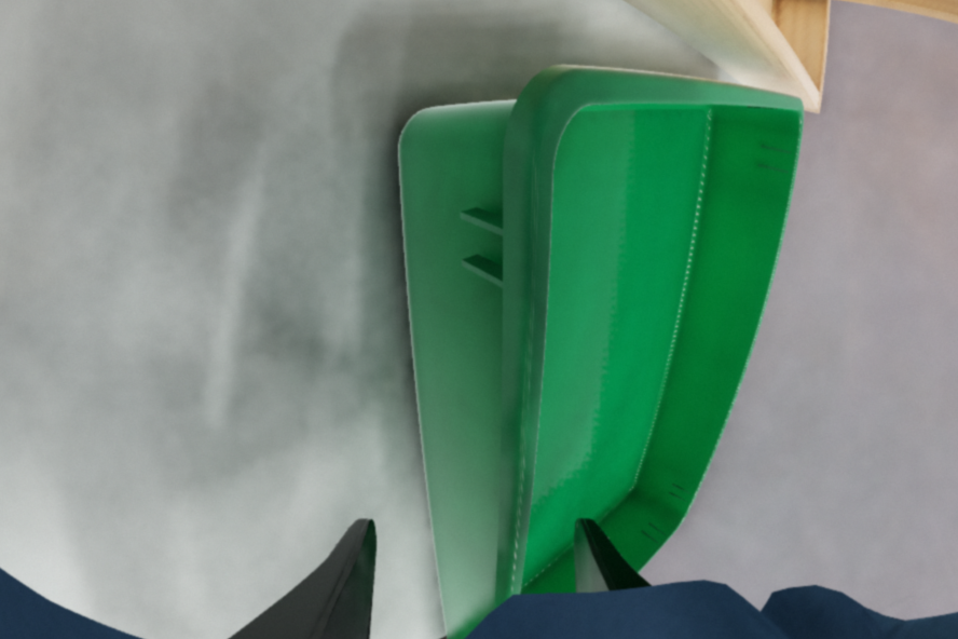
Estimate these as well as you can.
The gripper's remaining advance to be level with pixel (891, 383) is 6.1in.
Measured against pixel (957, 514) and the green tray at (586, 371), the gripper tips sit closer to the green tray.
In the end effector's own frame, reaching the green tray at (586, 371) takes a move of 2.4in right, 1.1in up and 5.1in forward.
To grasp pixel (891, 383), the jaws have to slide right.
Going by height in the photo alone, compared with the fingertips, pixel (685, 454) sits higher.
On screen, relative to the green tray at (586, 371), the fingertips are lower.
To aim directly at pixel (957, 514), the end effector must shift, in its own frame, down.
